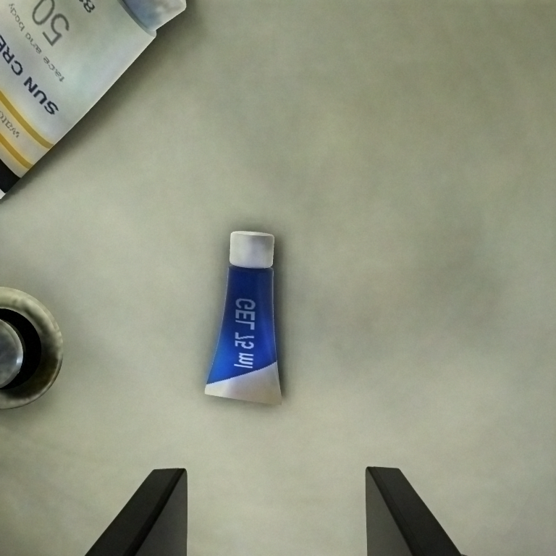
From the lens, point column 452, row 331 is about 156 millimetres away.
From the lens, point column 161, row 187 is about 181 millimetres away.
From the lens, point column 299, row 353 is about 179 millimetres away.
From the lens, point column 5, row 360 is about 177 millimetres away.
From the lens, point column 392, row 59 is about 148 millimetres away.
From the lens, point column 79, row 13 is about 130 millimetres away.
